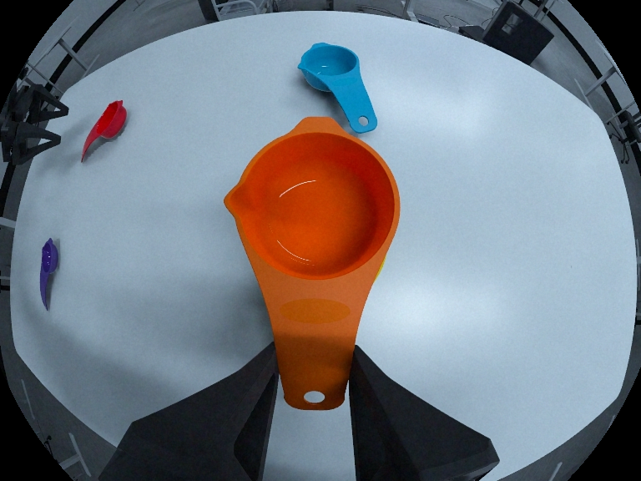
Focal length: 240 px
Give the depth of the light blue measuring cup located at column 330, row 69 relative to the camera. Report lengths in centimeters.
24.5 centimeters
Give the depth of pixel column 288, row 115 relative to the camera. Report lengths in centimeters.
23.6 centimeters
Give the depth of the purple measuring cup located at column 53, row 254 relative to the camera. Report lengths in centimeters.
20.0 centimeters
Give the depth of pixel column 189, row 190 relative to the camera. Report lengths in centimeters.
22.4 centimeters
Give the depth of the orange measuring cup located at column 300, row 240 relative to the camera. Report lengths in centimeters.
13.1 centimeters
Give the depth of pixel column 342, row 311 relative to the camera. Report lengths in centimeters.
9.1 centimeters
